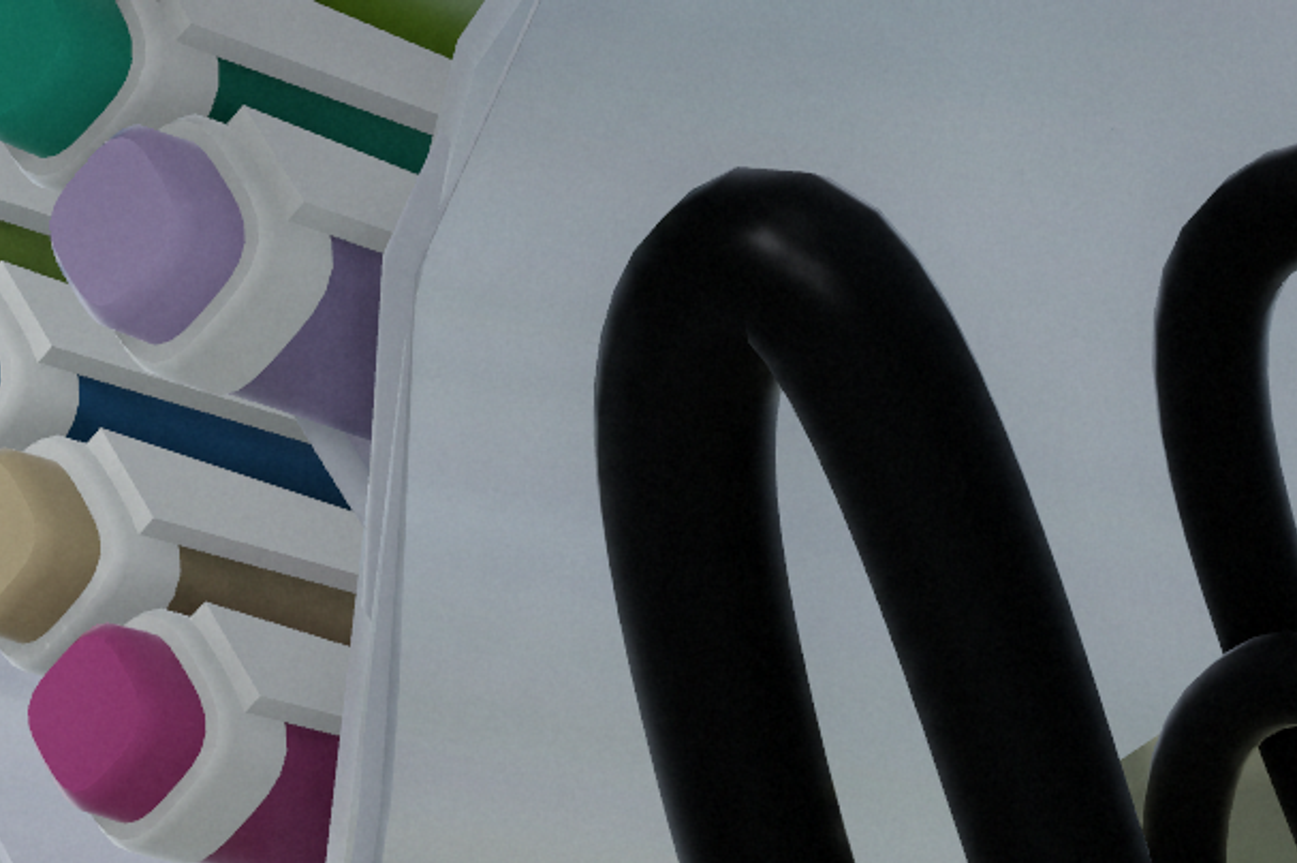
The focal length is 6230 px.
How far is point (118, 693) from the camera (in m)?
0.406
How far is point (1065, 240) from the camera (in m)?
0.395
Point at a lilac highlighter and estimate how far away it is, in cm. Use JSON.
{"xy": [197, 214], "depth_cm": 37.0}
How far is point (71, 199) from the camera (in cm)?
37.5
